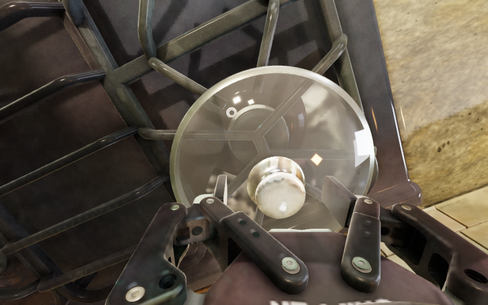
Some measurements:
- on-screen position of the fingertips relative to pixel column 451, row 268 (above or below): above
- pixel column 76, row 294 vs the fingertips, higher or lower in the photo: lower
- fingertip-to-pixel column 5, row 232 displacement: 314 millimeters left; 92 millimeters down; 58 millimeters forward
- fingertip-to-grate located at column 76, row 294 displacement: 254 millimeters left; 196 millimeters down; 58 millimeters forward
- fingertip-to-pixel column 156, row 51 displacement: 106 millimeters left; 108 millimeters up; 57 millimeters forward
